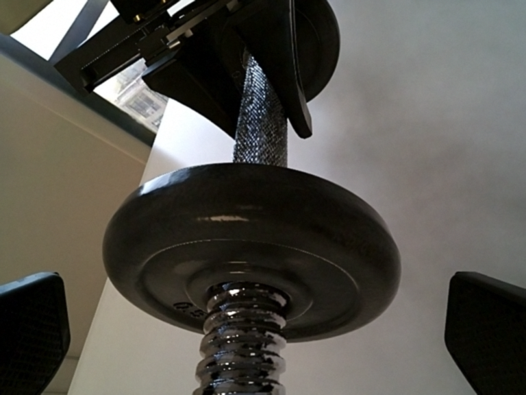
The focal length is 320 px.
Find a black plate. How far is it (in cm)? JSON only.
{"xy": [164, 267], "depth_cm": 9.3}
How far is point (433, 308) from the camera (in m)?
0.16
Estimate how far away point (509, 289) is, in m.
0.07
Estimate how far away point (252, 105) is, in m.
0.15
